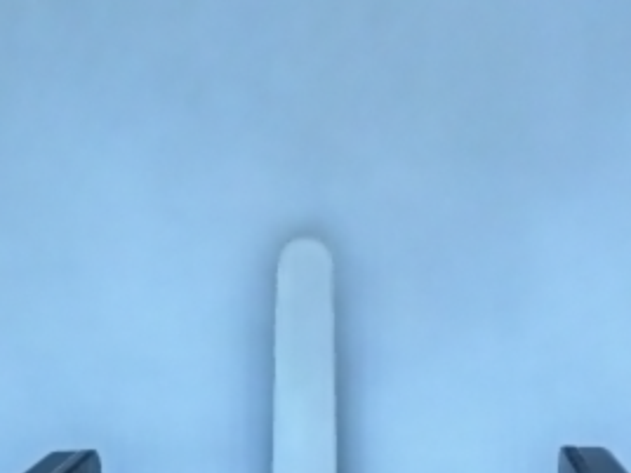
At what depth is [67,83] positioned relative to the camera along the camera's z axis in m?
0.172

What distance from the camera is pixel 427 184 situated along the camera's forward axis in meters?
0.171

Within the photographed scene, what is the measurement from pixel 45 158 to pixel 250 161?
0.033m

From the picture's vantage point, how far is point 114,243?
0.567ft

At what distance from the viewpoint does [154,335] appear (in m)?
0.173

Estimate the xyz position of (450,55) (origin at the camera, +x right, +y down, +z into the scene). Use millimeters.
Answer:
(22, -29, 170)

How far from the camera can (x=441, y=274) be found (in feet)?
0.564

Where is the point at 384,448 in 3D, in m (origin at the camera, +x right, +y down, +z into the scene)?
(0.012, 0.036, 0.173)

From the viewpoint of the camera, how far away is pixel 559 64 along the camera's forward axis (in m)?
0.170

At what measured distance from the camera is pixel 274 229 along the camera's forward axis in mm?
172

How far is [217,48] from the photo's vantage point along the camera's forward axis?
0.562 ft

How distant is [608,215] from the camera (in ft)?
0.560

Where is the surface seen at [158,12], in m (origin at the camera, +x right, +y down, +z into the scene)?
(-0.025, -0.035, 0.171)
